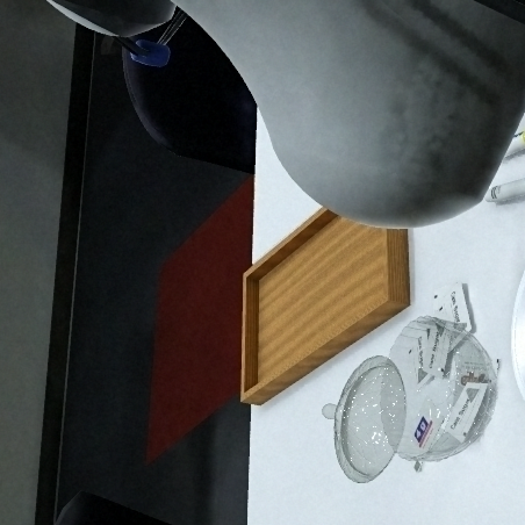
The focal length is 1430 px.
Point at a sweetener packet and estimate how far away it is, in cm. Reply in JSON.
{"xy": [455, 308], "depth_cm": 128.5}
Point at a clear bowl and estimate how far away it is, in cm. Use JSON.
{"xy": [440, 369], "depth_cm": 126.8}
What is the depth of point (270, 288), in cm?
163.4
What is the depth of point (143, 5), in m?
0.911
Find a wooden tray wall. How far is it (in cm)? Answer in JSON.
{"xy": [381, 306], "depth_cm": 136.7}
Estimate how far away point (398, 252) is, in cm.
138.4
